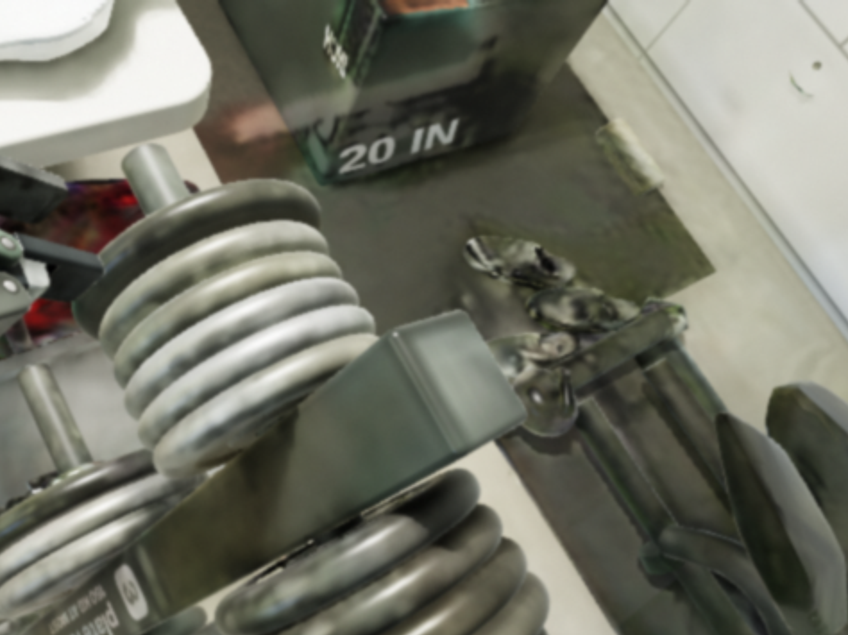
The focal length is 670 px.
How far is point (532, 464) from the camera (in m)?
1.527
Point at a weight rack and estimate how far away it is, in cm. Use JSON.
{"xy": [451, 374], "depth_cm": 24.1}
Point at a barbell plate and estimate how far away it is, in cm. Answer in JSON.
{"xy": [330, 580], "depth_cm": 24.4}
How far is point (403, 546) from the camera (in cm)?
25.0
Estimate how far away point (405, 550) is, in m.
0.250
